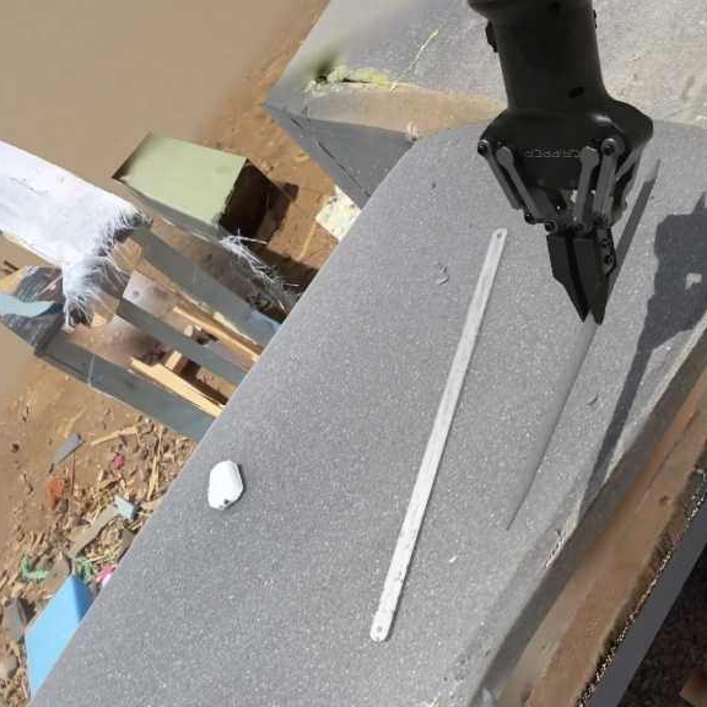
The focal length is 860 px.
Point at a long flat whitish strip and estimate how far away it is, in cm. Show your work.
Location: (438, 436)
Opposite edges: (376, 640), (500, 228)
Apparent span = √((500 - 376)² + (640 - 228)²) = 430 px
Real span ≈ 30.3 cm
Depth = focal length × real span / apparent span = 860 × 30.3 / 430 = 60.6 cm
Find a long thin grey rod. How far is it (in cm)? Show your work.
Location: (565, 386)
Opposite edges: (506, 530), (593, 317)
Apparent span = √((593 - 506)² + (530 - 317)²) = 230 px
Real span ≈ 13.2 cm
Depth = focal length × real span / apparent span = 860 × 13.2 / 230 = 49.4 cm
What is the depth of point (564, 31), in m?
0.405
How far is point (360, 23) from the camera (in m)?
0.913
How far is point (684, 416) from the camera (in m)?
0.578
